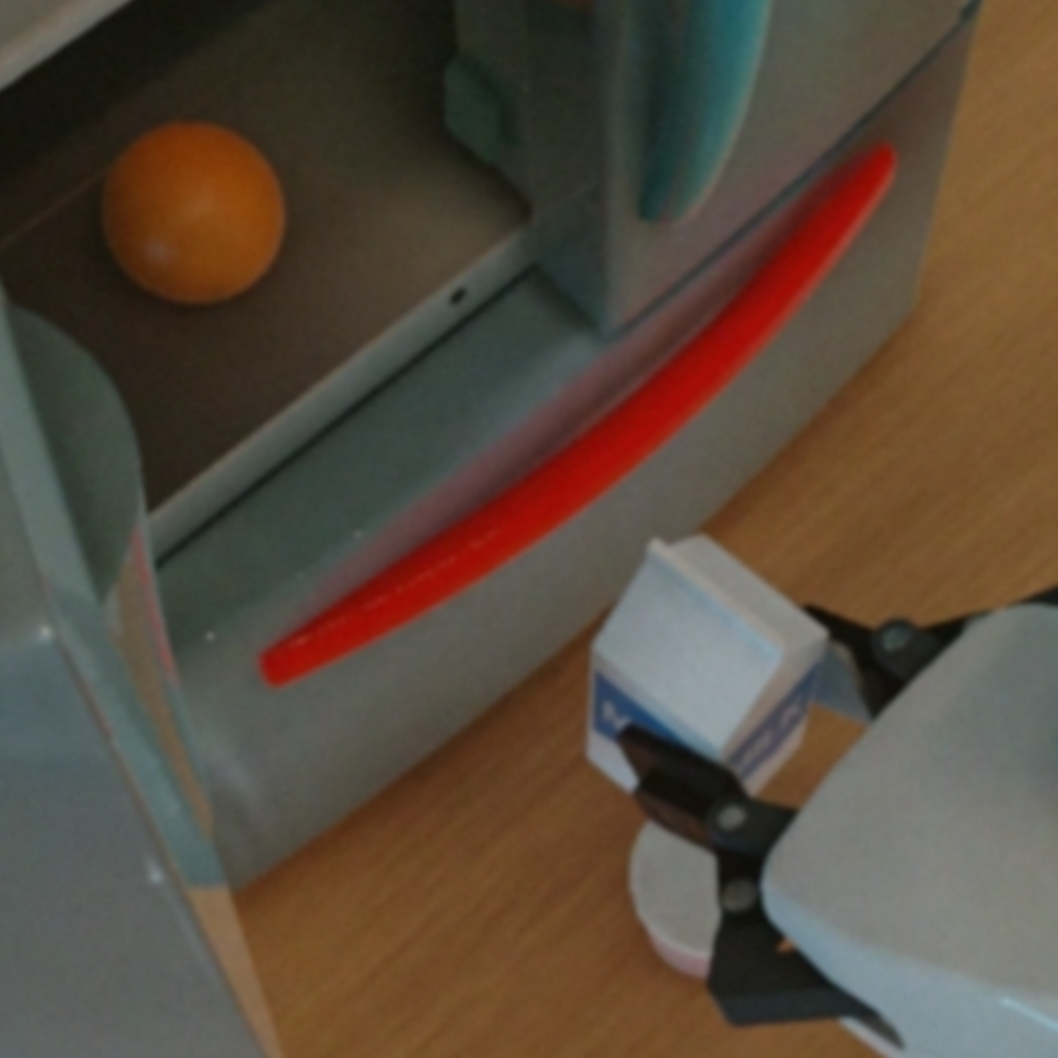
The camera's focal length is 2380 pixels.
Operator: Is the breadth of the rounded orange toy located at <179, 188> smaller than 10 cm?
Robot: yes
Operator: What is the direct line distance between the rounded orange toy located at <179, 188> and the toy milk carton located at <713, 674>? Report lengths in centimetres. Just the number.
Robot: 20.7
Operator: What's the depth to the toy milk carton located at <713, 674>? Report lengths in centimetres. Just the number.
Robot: 57.2
